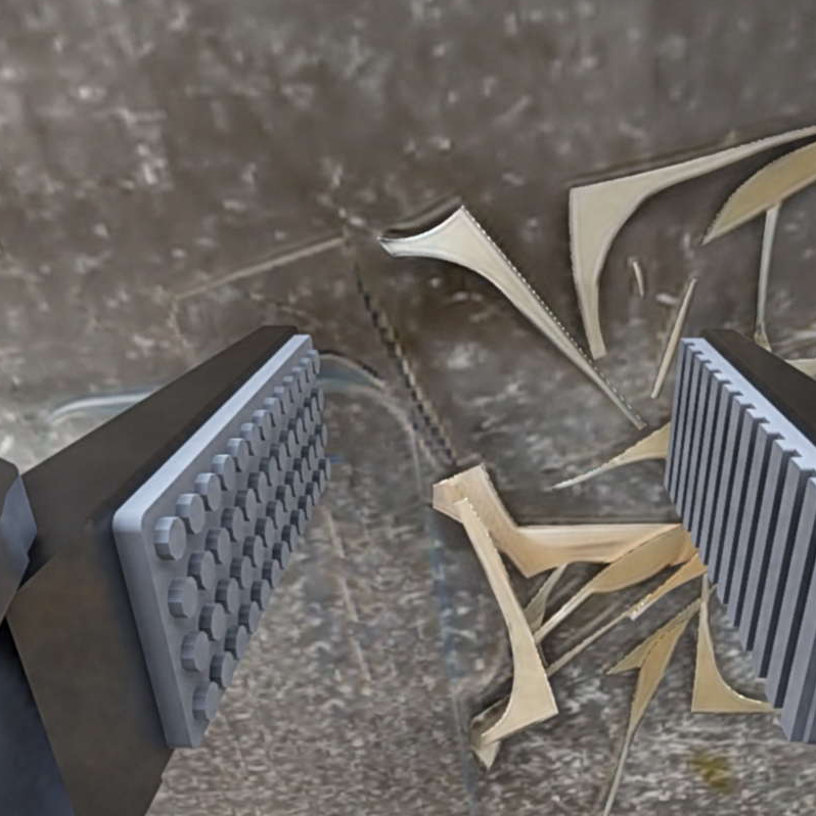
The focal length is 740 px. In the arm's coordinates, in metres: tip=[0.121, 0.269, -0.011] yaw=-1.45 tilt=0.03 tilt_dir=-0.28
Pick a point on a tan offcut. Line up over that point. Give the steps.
Tan offcut: at (675, 547)
Spot straight below the gripper: (494, 330)
Gap right in the picture ≈ 0.042 m
Gap up in the picture ≈ -0.049 m
Picture right, in the arm's axes = (cos(yaw), sin(yaw)) = (cos(-1.45), sin(-1.45)) = (0.121, -0.993)
Picture up, in the arm's axes = (-sin(yaw), cos(yaw)) = (0.993, 0.121)
Move = gap right * picture right + gap up * picture up = 0.042 * (0.121, -0.993) + (-0.049) * (0.993, 0.121) = (-0.044, -0.048) m
New position = tip + move = (0.121, 0.269) + (-0.044, -0.048) = (0.077, 0.221) m
Distance to move = sqrt((-0.044)^2 + (-0.048)^2) = 0.065 m
Lined up before moving (within 0.02 m)? 0.065 >= 0.02, so no
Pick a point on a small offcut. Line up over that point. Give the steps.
Small offcut: at (474, 245)
Spot straight below the gripper: (494, 330)
Gap right in the picture ≈ -0.005 m
Gap up in the picture ≈ 0.017 m
Picture right, in the arm's axes = (cos(yaw), sin(yaw)) = (cos(-1.45), sin(-1.45)) = (0.121, -0.993)
Picture up, in the arm's axes = (-sin(yaw), cos(yaw)) = (0.993, 0.121)
Move = gap right * picture right + gap up * picture up = -0.005 * (0.121, -0.993) + 0.017 * (0.993, 0.121) = (0.016, 0.007) m
New position = tip + move = (0.121, 0.269) + (0.016, 0.007) = (0.137, 0.276) m
Distance to move = sqrt(0.016^2 + 0.007^2) = 0.017 m
Lined up before moving (within 0.02 m)? 0.017 < 0.02, so yes
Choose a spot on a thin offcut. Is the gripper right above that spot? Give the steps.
Thin offcut: at (609, 212)
Spot straight below the gripper: (494, 330)
Gap right in the picture ≈ 0.022 m
Gap up in the picture ≈ 0.024 m
Picture right, in the arm's axes = (cos(yaw), sin(yaw)) = (cos(-1.45), sin(-1.45)) = (0.121, -0.993)
Picture up, in the arm's axes = (-sin(yaw), cos(yaw)) = (0.993, 0.121)
Move = gap right * picture right + gap up * picture up = 0.022 * (0.121, -0.993) + 0.024 * (0.993, 0.121) = (0.026, -0.019) m
New position = tip + move = (0.121, 0.269) + (0.026, -0.019) = (0.147, 0.250) m
Distance to move = sqrt(0.026^2 + (-0.019)^2) = 0.032 m
Lined up (within 0.02 m)? 0.032 >= 0.02, so no
